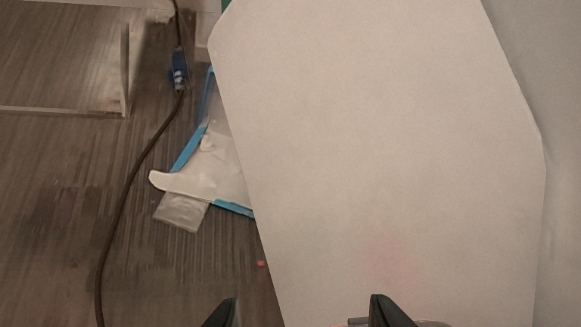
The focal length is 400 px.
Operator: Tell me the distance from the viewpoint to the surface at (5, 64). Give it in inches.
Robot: About 54 in.
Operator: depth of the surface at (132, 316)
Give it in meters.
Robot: Its depth is about 0.94 m.
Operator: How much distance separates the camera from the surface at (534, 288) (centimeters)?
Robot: Its depth is about 56 cm.
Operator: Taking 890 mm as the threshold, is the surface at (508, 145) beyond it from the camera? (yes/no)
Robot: no
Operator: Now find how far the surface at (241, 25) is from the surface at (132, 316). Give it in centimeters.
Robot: Just about 78 cm.
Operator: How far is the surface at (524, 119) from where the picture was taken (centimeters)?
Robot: The camera is 57 cm from the surface at (524, 119).
